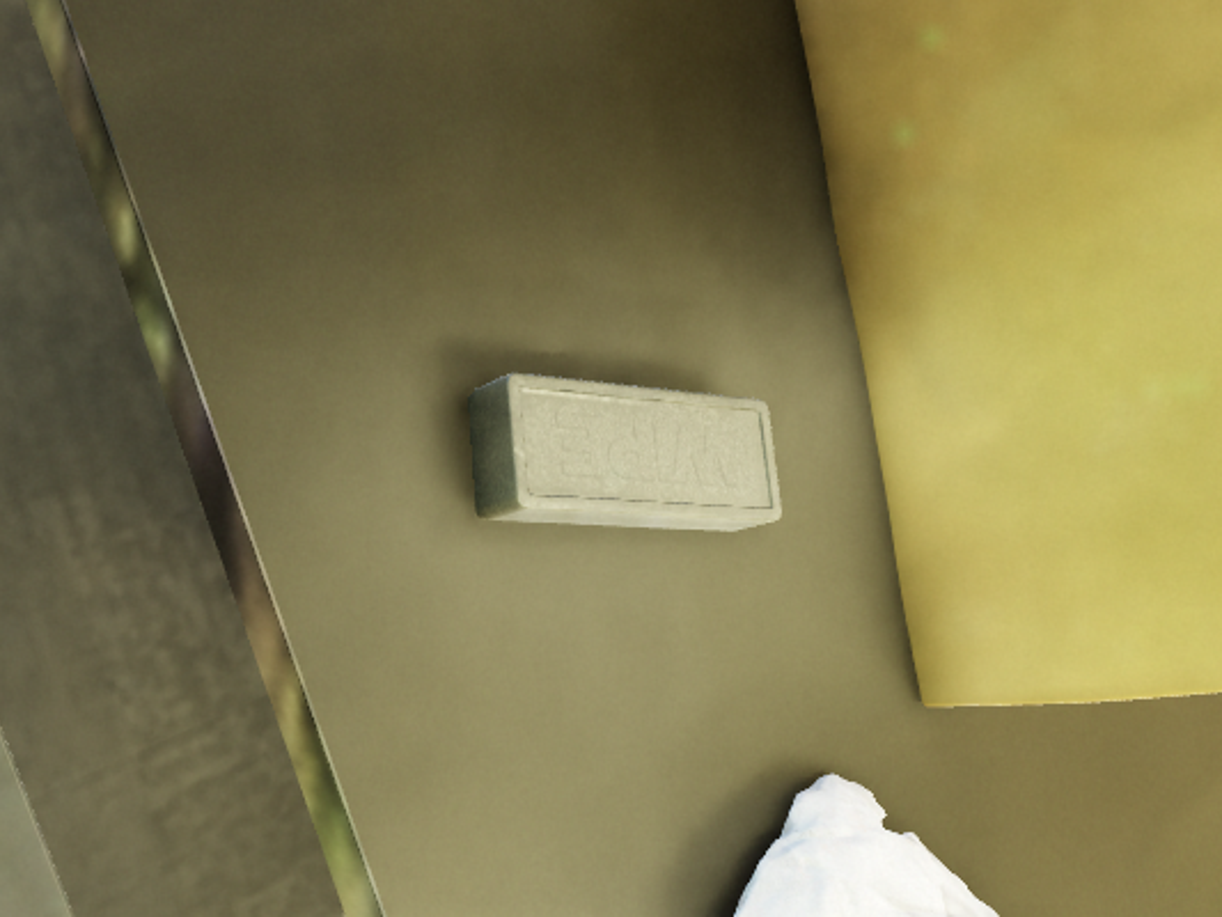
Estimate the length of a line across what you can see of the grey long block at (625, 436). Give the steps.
True span ≈ 5.4 cm
Edge pixels: (621, 527), (628, 385)
Span in pixels = √((628 - 621)² + (527 - 385)²) = 142 px
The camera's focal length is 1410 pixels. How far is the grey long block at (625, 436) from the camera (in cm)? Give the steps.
Depth = focal length × true span / span in pixels = 1410 × 5.4 / 142 = 53.6 cm
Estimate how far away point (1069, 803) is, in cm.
65.8
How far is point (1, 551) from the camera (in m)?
1.127
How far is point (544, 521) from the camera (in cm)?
52.6
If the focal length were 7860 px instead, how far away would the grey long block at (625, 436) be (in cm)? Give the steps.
Depth = focal length × true span / span in pixels = 7860 × 5.4 / 142 = 298.9 cm
